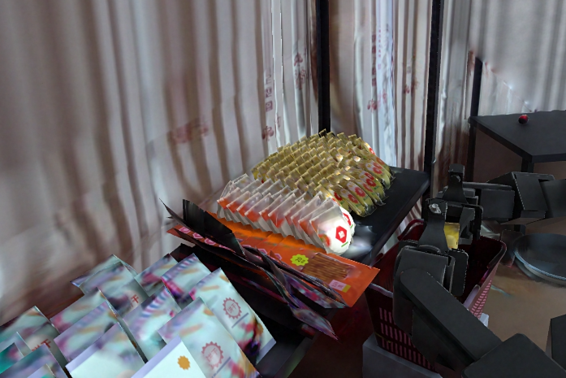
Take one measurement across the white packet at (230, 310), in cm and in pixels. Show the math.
Physical span: about 15.5 cm
Endpoints: (202, 279), (267, 351)
Span in pixels = sqrt((267 - 202)^2 + (351 - 279)^2) = 97 px
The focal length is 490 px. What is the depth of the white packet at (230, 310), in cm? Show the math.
Depth = focal length * physical span / span in pixels = 490 * 15.5 / 97 = 78.3 cm
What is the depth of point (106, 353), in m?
0.65
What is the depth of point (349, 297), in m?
0.90
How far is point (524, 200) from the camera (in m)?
1.08
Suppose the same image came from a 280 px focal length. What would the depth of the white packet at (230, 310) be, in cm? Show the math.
Depth = focal length * physical span / span in pixels = 280 * 15.5 / 97 = 44.7 cm
